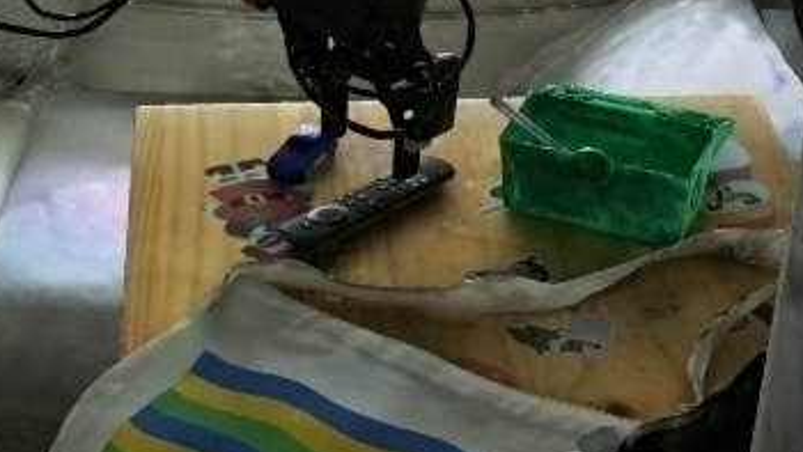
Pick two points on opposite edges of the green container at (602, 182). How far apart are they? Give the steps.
Actual size ~ 14.9 cm
Edge pixels: (498, 141), (706, 183)
Size in pixels = sqrt((706 - 498)**2 + (183 - 141)**2) = 212 px
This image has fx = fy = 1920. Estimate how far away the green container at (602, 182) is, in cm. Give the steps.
Distance from the camera = focal length * actual size / size in pixels = 1920 * 14.9 / 212 = 134.9 cm
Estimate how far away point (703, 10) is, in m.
2.507
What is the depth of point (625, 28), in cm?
256.8
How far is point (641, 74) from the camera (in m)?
2.466
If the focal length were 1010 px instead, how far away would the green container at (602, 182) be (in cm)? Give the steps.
Distance from the camera = focal length * actual size / size in pixels = 1010 * 14.9 / 212 = 71.0 cm
